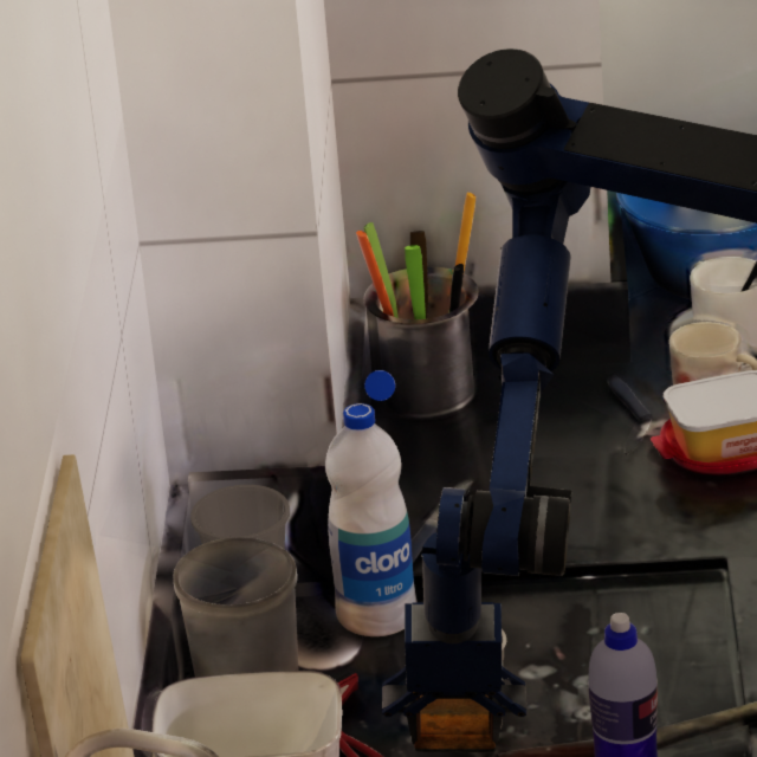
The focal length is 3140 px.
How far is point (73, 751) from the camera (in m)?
2.328
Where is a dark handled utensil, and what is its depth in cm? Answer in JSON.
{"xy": [644, 421], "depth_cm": 339.8}
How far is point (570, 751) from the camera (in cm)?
290.6
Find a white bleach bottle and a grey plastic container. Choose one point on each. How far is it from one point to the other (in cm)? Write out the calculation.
White bleach bottle: pixel (361, 556), depth ≈ 309.2 cm
Grey plastic container: pixel (225, 582), depth ≈ 306.6 cm
Gap in the image plane ≈ 13.7 cm
Depth gap = 309.2 - 306.6 = 2.6 cm
Distance = √(gap in the image plane² + depth gap²) = √(13.7² + 2.6²) = 13.9 cm
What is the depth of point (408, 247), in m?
3.343
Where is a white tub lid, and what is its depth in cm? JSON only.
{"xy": [693, 405], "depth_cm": 330.9}
